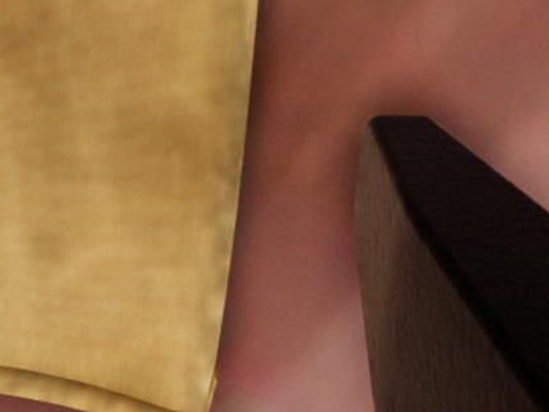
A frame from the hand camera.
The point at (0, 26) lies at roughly 0.08 metres from the camera.
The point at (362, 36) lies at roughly 0.09 metres from the camera.
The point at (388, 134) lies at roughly 0.08 metres from the camera.
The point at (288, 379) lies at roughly 0.11 metres from the camera.
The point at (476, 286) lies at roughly 0.06 metres from the camera.
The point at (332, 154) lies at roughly 0.09 metres from the camera.
